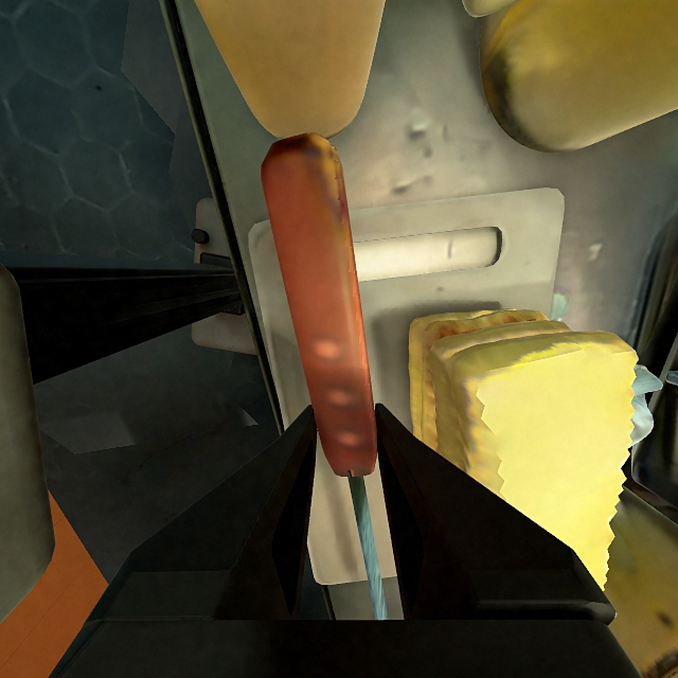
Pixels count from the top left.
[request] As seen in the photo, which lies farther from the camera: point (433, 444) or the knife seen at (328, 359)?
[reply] point (433, 444)
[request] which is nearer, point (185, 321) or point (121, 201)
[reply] point (185, 321)
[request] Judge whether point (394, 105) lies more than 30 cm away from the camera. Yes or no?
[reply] no
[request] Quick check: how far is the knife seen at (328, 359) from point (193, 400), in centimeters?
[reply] 121.4
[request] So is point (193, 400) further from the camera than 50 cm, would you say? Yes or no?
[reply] yes
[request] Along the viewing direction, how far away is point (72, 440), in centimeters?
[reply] 111.9
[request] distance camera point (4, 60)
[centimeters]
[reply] 76.0
